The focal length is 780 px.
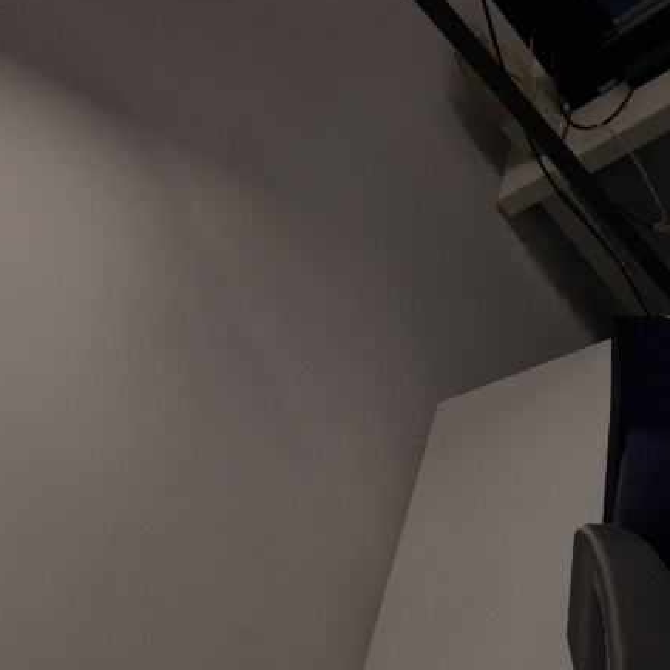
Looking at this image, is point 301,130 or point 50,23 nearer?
point 50,23

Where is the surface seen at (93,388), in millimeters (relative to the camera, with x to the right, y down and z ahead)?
(-221, 48, 714)

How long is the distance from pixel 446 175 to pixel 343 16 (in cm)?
32.0

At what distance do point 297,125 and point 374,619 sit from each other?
0.65 metres

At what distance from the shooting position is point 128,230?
80.3 centimetres

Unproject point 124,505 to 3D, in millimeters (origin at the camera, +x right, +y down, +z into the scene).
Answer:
(-186, 150, 696)

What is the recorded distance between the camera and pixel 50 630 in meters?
0.62

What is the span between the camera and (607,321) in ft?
5.17

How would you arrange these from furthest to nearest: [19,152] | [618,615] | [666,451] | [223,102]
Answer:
[223,102] > [19,152] > [666,451] > [618,615]

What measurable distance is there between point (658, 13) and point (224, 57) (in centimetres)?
76.0

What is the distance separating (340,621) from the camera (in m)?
0.82

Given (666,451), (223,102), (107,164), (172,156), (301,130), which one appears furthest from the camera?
(301,130)

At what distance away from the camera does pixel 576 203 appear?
133.6cm

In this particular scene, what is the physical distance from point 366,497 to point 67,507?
0.37 metres

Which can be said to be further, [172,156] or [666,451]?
[172,156]

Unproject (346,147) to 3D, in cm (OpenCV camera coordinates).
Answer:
(1.7, -27.9, 114.0)

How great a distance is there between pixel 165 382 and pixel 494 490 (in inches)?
14.60

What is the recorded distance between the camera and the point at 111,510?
0.69 metres

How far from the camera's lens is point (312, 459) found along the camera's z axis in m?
0.87

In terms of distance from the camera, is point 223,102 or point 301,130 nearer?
point 223,102

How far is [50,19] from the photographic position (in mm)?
827

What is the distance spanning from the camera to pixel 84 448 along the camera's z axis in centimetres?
68.8

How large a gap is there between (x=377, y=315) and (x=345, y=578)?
0.35 m
